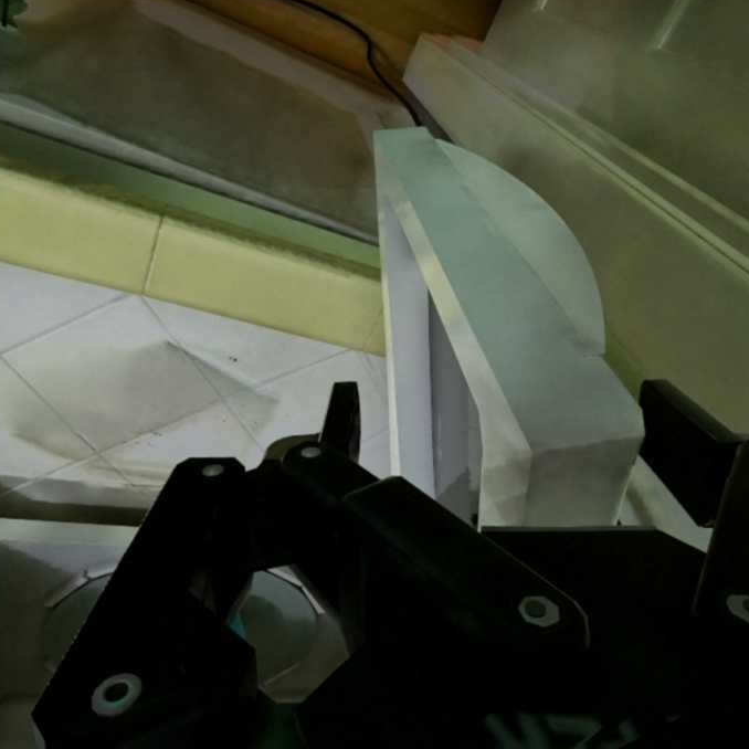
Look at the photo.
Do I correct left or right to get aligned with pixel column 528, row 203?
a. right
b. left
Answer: a. right
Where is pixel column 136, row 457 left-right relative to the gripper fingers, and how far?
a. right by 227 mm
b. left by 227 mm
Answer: b. left by 227 mm
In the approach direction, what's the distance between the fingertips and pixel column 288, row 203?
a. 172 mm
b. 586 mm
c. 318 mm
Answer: c. 318 mm
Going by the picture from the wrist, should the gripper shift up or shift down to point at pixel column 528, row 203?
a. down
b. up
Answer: b. up
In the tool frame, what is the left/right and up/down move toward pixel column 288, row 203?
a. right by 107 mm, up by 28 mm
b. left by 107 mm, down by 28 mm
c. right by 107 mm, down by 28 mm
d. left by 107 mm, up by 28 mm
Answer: d. left by 107 mm, up by 28 mm
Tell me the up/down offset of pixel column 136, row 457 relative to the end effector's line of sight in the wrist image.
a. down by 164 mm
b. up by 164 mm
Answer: a. down by 164 mm
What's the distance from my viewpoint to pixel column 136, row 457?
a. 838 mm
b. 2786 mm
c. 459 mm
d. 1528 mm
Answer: c. 459 mm
